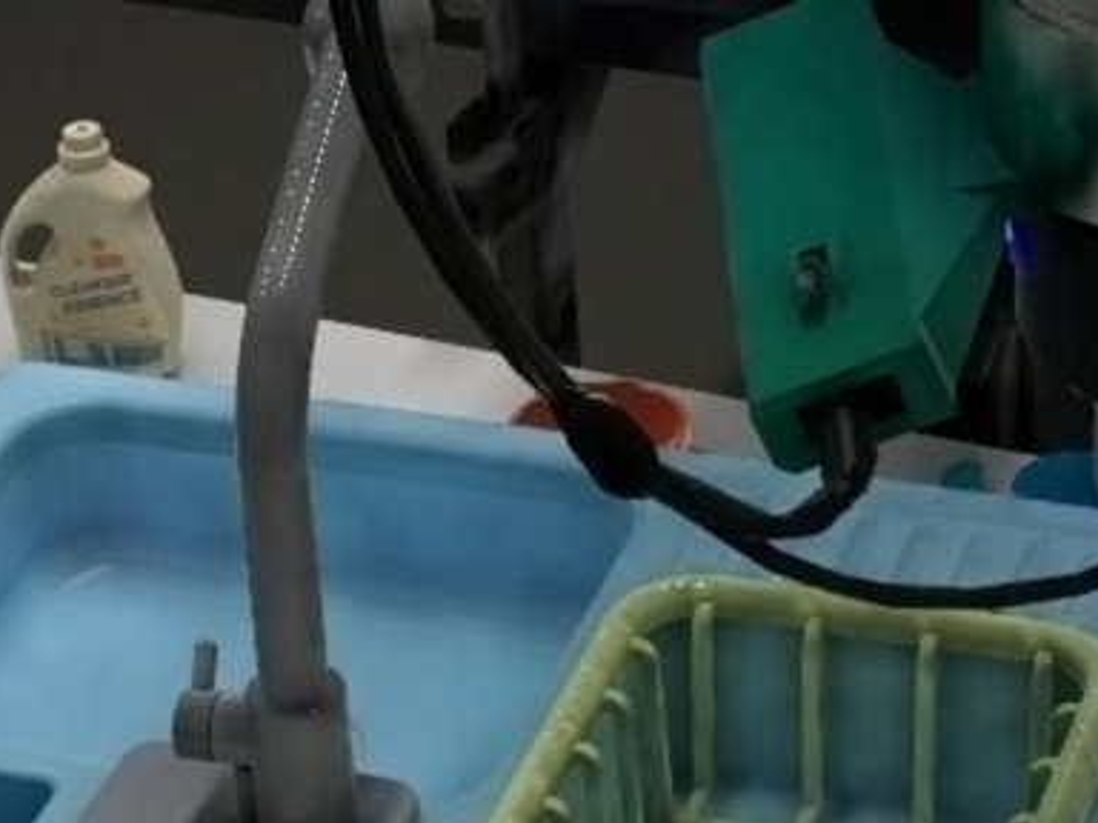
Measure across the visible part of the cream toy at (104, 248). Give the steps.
Physical span ≈ 5.9 cm
Edge pixels: (0, 248), (167, 248)
Span in pixels = 167 − 0 = 167 px
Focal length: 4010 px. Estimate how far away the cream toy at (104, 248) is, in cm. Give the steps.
Depth = focal length × physical span ÷ span in pixels = 4010 × 5.9 ÷ 167 = 141.7 cm
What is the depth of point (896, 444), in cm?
134.7
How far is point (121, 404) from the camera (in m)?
1.22
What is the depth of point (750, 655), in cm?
110.4
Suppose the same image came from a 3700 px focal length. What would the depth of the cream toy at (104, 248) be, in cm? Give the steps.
Depth = focal length × physical span ÷ span in pixels = 3700 × 5.9 ÷ 167 = 130.7 cm
